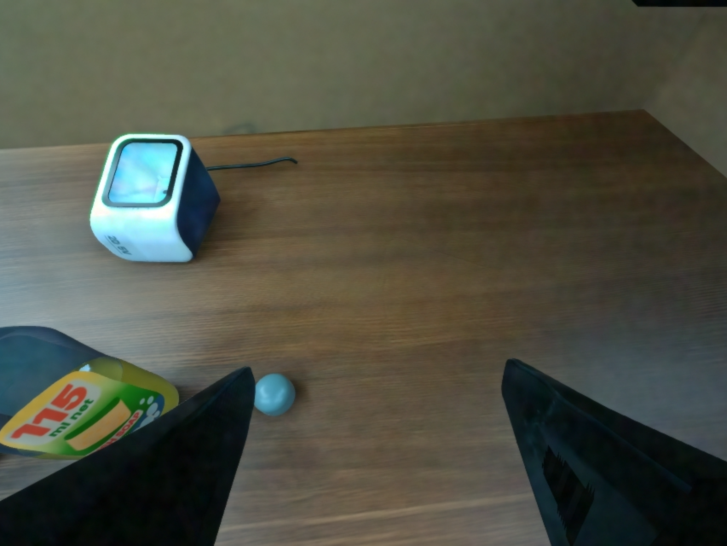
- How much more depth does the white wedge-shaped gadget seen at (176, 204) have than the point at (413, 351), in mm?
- 44 mm.
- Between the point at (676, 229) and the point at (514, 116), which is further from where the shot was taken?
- The point at (514, 116).
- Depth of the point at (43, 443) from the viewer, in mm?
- 182 mm.
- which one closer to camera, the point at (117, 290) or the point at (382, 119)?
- The point at (117, 290).
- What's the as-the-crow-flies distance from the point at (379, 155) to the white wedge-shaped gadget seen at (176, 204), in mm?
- 279 mm.
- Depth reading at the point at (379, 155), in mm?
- 460 mm.
